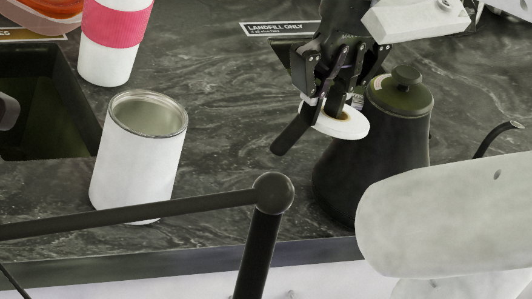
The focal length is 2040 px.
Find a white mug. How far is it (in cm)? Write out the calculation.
Pixel: (137, 164)
Opposite edges: (100, 144), (178, 163)
Apparent size = sqrt((178 - 100)^2 + (163 - 144)^2) = 80 px
True size ≈ 9.1 cm
Distance = focal length * true size / apparent size = 2040 * 9.1 / 80 = 232.1 cm
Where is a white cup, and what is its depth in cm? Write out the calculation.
Pixel: (111, 4)
Opposite edges: (83, 8), (146, 26)
Apparent size = sqrt((146 - 83)^2 + (26 - 8)^2) = 66 px
True size ≈ 8.2 cm
Distance = focal length * true size / apparent size = 2040 * 8.2 / 66 = 253.5 cm
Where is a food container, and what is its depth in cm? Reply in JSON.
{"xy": [19, 11], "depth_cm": 263.2}
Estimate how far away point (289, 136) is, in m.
2.443
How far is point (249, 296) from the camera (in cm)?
188.9
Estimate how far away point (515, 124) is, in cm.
247.0
